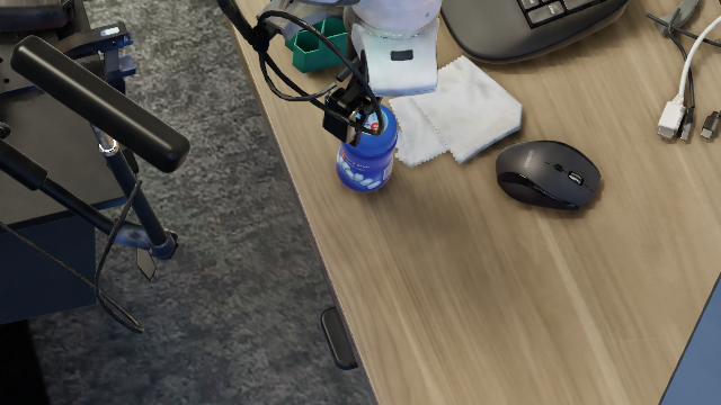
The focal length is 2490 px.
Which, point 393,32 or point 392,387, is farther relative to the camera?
point 392,387

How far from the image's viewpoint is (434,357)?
2.475 metres

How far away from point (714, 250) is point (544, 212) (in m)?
0.179

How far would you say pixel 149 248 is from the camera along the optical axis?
231.0 cm

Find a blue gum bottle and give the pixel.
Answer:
(379, 165)

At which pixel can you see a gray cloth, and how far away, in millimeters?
(469, 102), 2601 millimeters

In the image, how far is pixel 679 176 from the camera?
102.19 inches

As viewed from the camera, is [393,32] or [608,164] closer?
[393,32]

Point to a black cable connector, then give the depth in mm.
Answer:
[685, 127], 2615 mm

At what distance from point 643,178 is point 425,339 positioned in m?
0.301

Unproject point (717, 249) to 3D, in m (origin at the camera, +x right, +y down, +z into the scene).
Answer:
(0.367, 0.048, 2.558)

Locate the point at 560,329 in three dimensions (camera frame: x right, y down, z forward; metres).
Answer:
(0.201, 0.127, 2.501)

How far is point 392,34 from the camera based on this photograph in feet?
7.405

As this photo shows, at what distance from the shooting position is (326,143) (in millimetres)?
2580

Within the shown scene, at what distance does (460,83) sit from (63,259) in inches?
17.86

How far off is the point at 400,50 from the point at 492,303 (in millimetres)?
357

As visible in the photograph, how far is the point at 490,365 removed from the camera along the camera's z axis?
247.6cm

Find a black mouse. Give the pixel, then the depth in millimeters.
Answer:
[564, 183], 2543 millimeters

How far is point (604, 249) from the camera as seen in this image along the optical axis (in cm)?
254.8

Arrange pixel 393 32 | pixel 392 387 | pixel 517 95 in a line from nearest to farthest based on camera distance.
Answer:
1. pixel 393 32
2. pixel 392 387
3. pixel 517 95

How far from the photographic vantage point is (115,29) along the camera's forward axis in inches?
99.15
